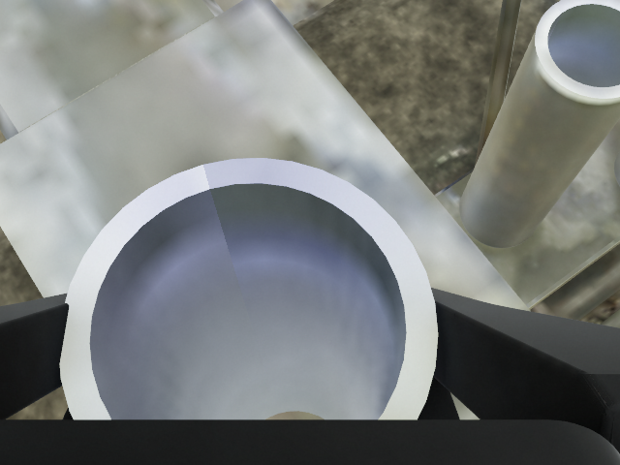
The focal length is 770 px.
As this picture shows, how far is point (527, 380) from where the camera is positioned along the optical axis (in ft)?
0.20

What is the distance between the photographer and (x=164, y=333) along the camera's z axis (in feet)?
0.41

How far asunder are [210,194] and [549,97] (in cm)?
22.0

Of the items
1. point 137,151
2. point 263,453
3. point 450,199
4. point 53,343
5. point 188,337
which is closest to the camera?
point 263,453

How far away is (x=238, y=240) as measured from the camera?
116 mm

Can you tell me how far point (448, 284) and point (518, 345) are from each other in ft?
1.03

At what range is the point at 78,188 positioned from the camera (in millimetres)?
394

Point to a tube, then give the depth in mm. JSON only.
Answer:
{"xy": [531, 132], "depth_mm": 315}

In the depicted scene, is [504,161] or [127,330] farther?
[504,161]

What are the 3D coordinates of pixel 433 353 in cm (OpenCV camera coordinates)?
(1.4, 1.4, 9.0)

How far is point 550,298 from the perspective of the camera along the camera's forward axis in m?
0.46

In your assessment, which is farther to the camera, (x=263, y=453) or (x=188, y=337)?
(x=188, y=337)

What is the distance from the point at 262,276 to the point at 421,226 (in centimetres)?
26.1

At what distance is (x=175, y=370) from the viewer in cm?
14.1

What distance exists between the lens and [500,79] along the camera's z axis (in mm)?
418

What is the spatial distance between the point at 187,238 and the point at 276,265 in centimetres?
2.2

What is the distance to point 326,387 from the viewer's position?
8.01 inches

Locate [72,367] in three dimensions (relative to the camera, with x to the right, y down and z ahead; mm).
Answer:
(-28, 16, 90)
